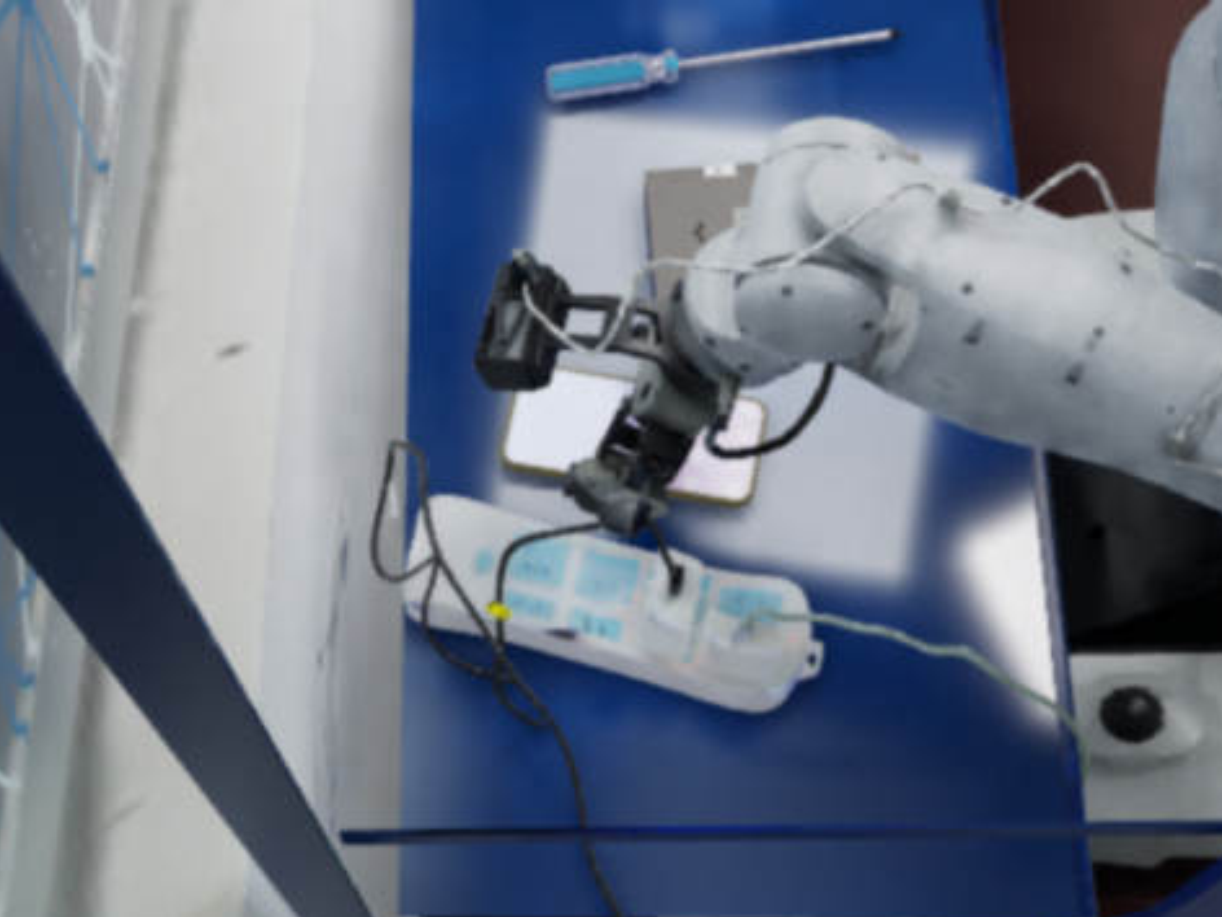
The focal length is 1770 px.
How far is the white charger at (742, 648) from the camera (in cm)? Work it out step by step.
Real size ≈ 4.2 cm
Endpoints: (703, 639), (779, 657)
Size in pixels = sqrt((779 - 703)^2 + (657 - 639)^2) = 78 px
Depth = focal length * real size / size in pixels = 1770 * 4.2 / 78 = 95.3 cm
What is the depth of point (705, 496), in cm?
108.3
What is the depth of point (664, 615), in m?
0.979
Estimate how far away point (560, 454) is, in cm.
110.1
